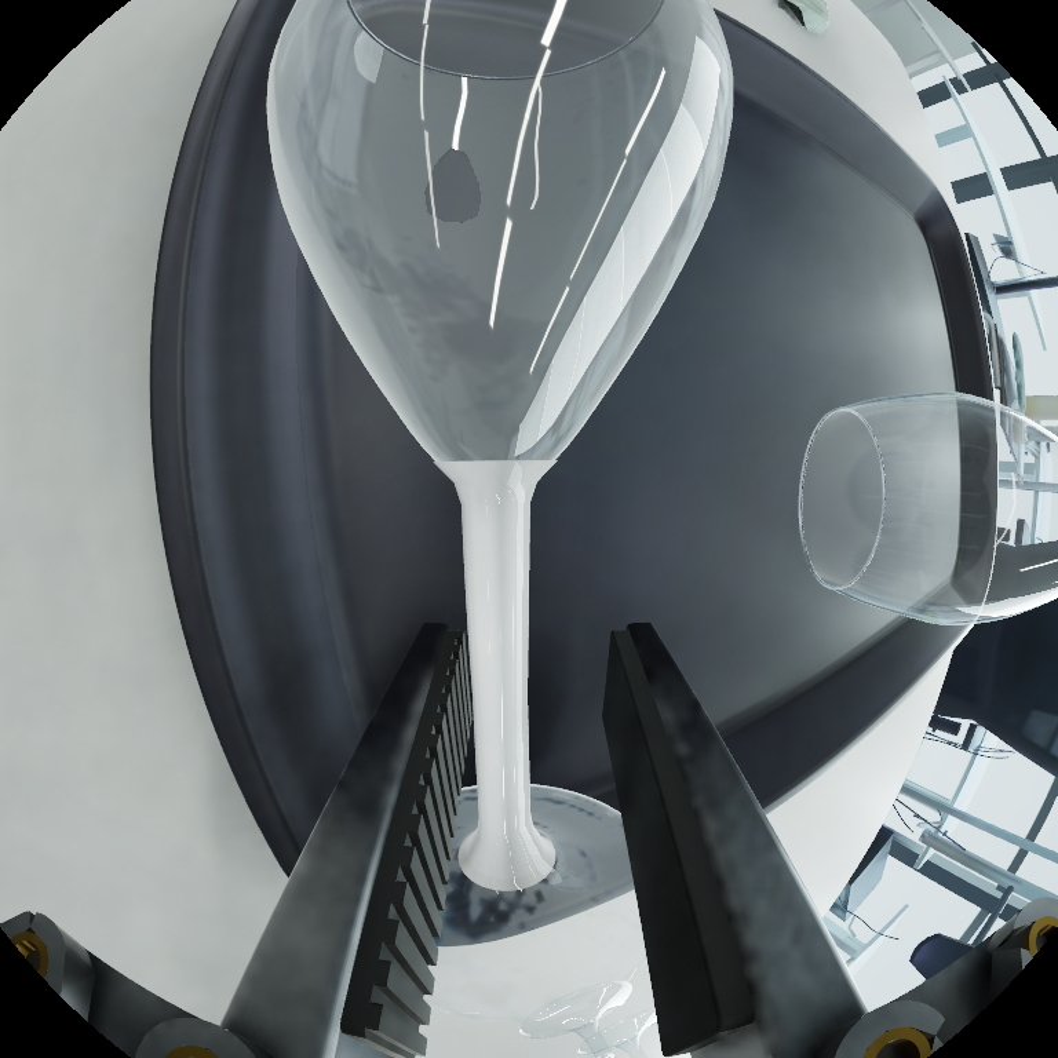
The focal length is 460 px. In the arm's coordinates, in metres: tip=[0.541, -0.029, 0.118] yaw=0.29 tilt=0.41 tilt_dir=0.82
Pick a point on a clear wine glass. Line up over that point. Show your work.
Clear wine glass: pixel (971, 481)
Where the gripper would land: (494, 632)
Gap right in the image ≈ 0.107 m
Gap up in the image ≈ 0.039 m
Image right, in the arm's axes = (cos(yaw), sin(yaw)) = (cos(0.29), sin(0.29)) = (0.958, 0.286)
Image up, in the arm's axes = (-sin(yaw), cos(yaw)) = (-0.286, 0.958)
Move = gap right * image right + gap up * image up = 0.107 * (0.958, 0.286) + 0.039 * (-0.286, 0.958) = (0.091, 0.068) m
New position = tip + move = (0.541, -0.029) + (0.091, 0.068) = (0.632, 0.039) m
Distance to move = sqrt(0.091^2 + 0.068^2) = 0.114 m
Lined up before moving (within 0.02 m)? 0.114 >= 0.02, so no
